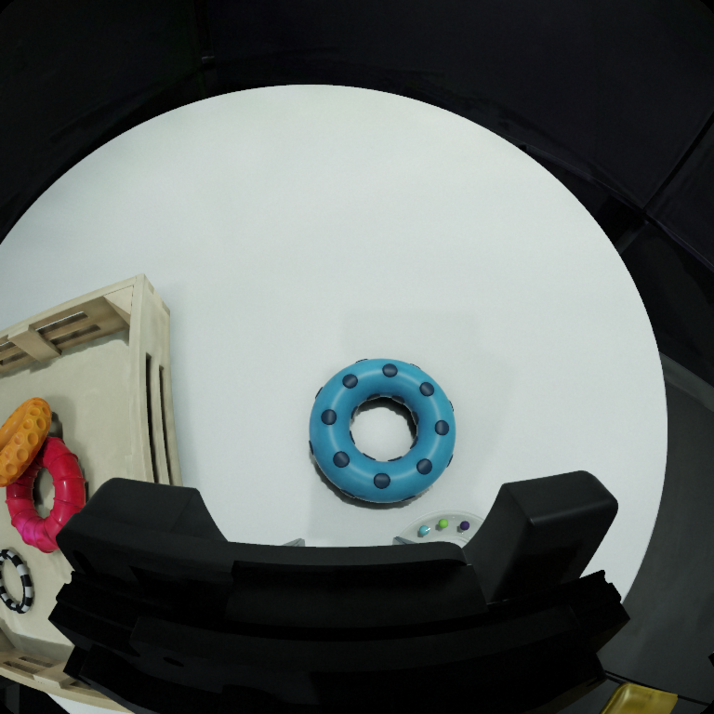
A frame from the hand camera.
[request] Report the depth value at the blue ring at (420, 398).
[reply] 0.218 meters.
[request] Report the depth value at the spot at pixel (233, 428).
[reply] 0.227 meters.
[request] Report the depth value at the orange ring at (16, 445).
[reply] 0.149 meters.
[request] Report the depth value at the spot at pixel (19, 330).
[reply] 0.189 meters.
